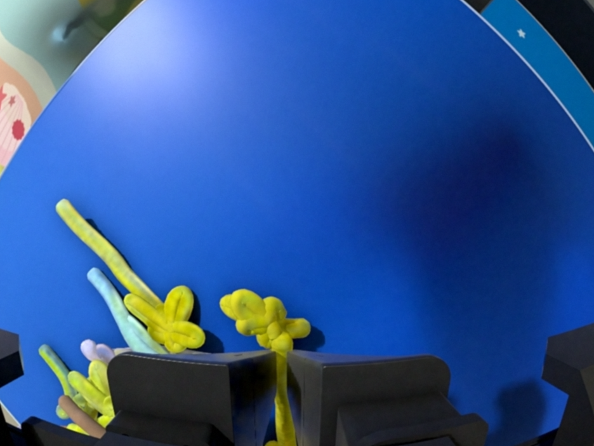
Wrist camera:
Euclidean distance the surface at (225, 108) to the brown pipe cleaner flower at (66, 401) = 16.3 cm
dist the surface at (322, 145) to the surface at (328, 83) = 3.1 cm
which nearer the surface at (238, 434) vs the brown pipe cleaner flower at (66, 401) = the surface at (238, 434)
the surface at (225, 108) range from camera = 14.4 cm
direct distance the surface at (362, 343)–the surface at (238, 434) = 9.2 cm
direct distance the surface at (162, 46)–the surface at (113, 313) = 13.4 cm
